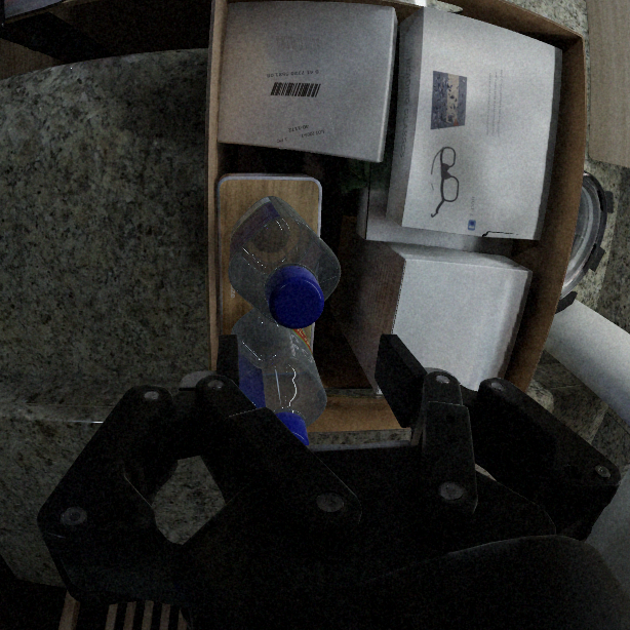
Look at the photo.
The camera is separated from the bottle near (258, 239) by 25.0 centimetres.
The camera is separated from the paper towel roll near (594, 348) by 54.7 centimetres.
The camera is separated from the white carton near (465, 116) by 31.3 centimetres.
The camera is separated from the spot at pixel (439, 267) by 36.5 centimetres.
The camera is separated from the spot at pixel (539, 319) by 38.8 centimetres.
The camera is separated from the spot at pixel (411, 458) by 9.6 centimetres.
